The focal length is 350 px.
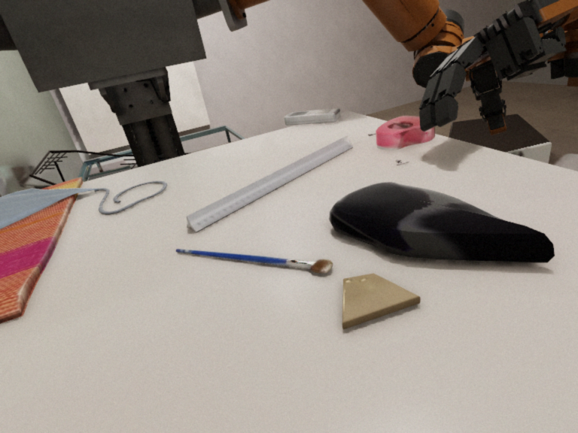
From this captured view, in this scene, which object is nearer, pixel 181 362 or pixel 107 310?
pixel 181 362

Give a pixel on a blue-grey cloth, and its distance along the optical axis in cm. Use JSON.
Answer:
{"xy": [28, 202], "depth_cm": 63.8}

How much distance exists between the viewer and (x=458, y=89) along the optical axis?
46.9 cm

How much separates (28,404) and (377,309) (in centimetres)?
26.3

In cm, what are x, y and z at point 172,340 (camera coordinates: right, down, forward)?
(-9.4, 10.0, 28.8)

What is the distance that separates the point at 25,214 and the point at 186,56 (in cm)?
43.4

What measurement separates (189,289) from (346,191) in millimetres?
244

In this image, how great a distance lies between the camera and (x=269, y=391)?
23.2 cm

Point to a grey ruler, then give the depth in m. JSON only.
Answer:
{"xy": [221, 211], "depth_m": 0.469}

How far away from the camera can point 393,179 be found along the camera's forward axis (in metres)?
0.487

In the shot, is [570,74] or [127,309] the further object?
[570,74]

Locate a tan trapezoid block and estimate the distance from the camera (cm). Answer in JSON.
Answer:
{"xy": [367, 295], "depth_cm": 28.1}

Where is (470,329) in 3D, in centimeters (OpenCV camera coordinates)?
(12.6, 7.9, 24.7)

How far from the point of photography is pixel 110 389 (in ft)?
0.838

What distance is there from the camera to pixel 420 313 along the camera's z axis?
0.880ft

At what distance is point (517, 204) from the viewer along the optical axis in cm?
37.8

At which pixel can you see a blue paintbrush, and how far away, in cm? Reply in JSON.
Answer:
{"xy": [324, 267], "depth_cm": 32.6}

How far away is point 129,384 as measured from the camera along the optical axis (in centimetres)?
25.6

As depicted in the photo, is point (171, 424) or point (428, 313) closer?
point (171, 424)

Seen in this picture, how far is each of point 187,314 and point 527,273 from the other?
285 mm

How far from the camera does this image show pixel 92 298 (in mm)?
360

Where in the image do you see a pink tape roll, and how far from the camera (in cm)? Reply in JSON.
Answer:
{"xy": [391, 130], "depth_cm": 58.5}
